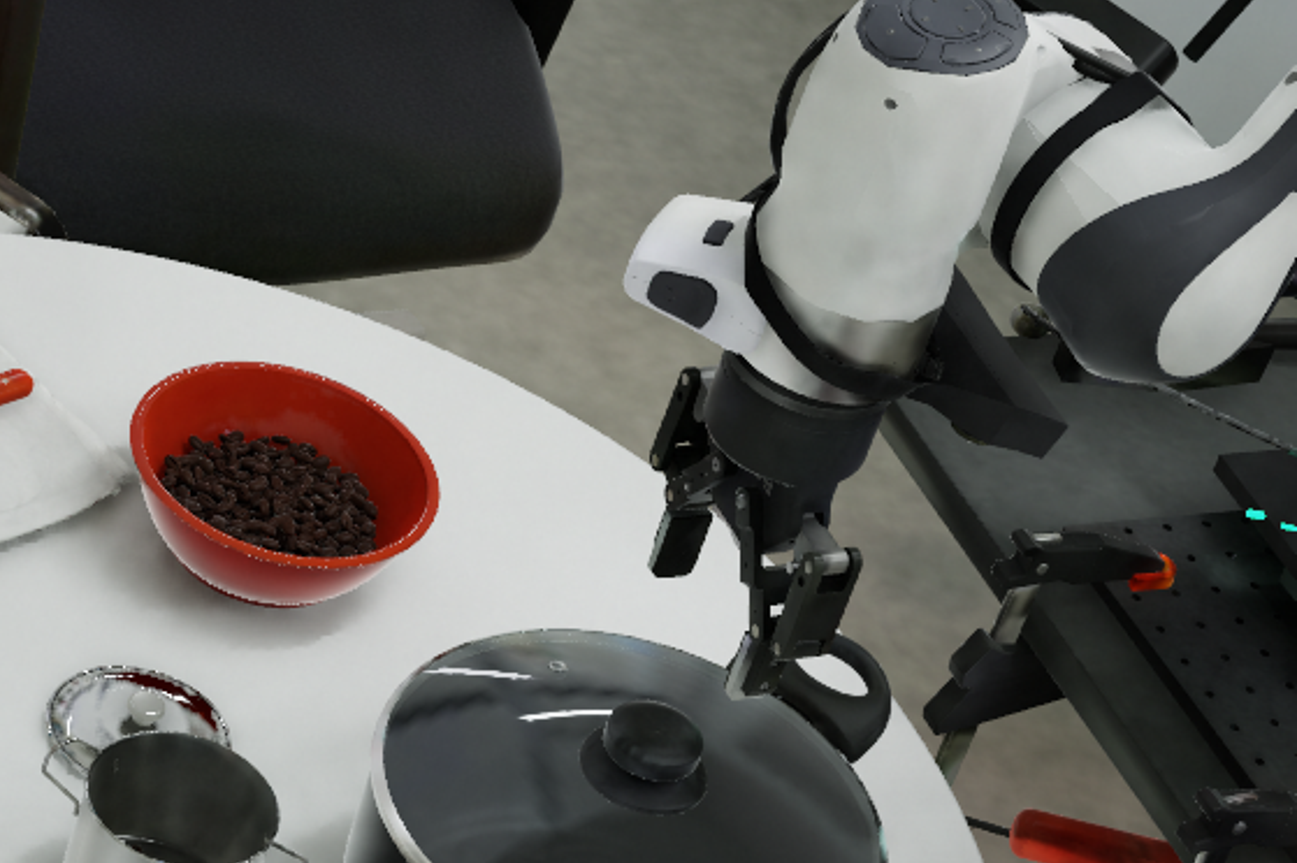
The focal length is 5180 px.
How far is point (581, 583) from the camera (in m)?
2.71
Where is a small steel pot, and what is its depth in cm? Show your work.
Position in the image: (172, 796)
Edge pixels: (63, 861), (278, 828)
Span in the image = √((278 - 63)² + (861 - 828)²) = 218 px
True span ≈ 10.2 cm
Depth = focal length × true span / span in the image = 5180 × 10.2 / 218 = 242.4 cm
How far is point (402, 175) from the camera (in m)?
3.45
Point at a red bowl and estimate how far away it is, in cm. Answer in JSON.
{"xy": [182, 402], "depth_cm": 267.3}
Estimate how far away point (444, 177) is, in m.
3.46
